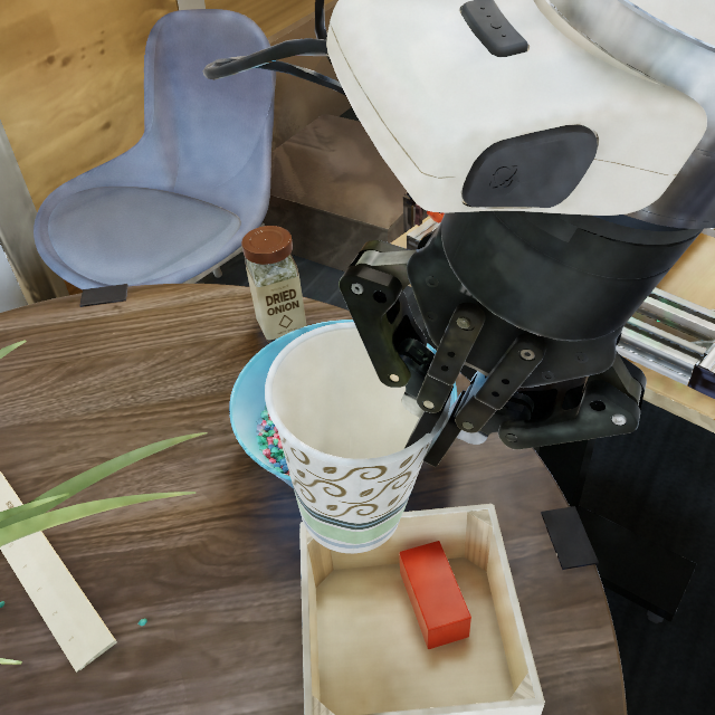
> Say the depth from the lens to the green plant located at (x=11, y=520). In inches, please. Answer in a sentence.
As far as I can tell, the green plant located at (x=11, y=520) is 15.0 inches from the camera.
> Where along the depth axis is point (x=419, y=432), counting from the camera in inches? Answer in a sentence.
From the lens, point (x=419, y=432) is about 13.2 inches away.
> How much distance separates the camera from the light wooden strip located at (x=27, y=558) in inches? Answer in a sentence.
As far as I can tell, the light wooden strip located at (x=27, y=558) is 21.6 inches from the camera.
